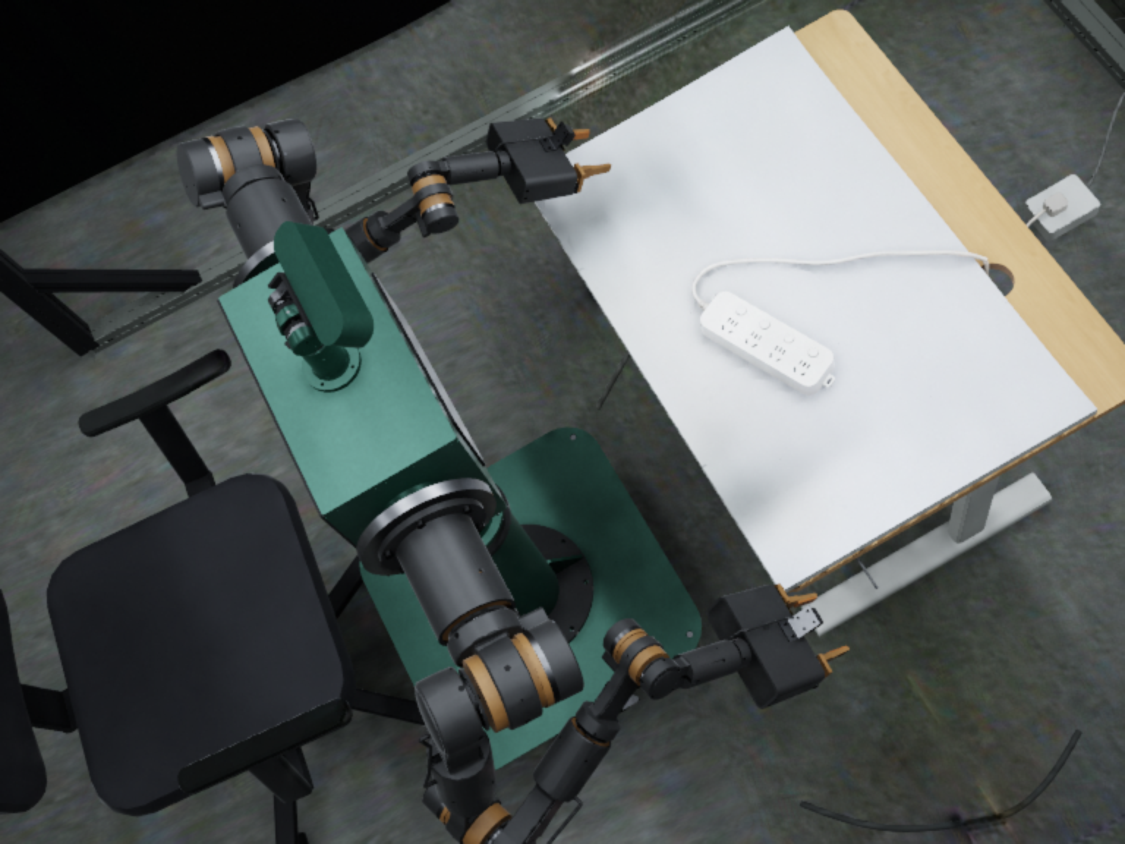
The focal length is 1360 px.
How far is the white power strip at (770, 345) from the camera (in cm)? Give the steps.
Actual span ≈ 23.4 cm
Edges: (699, 304), (834, 382)
Apparent span = √((834 - 699)² + (382 - 304)²) = 156 px
Depth = focal length × actual span / apparent span = 1360 × 23.4 / 156 = 204.0 cm
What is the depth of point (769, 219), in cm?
209.8
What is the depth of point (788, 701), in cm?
251.3
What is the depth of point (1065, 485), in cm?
256.4
